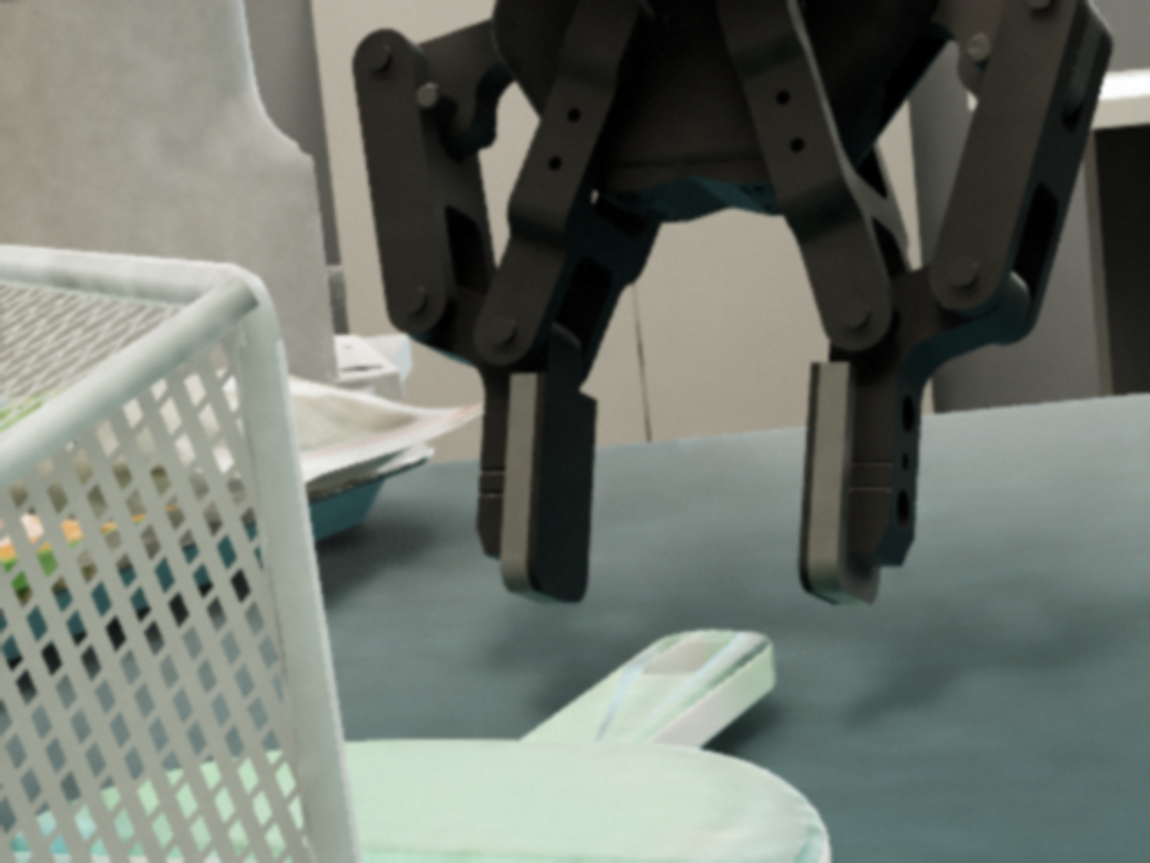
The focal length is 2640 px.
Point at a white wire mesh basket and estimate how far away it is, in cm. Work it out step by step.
Pixel: (223, 313)
Endpoints: (180, 260), (180, 853)
Size in the image = 853 - 260 = 593 px
Actual size ≈ 5.9 cm
Distance = focal length × actual size / size in the image = 2640 × 5.9 / 593 = 26.3 cm
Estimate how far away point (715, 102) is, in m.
0.453
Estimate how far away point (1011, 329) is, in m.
0.439
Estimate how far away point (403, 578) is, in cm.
60.1
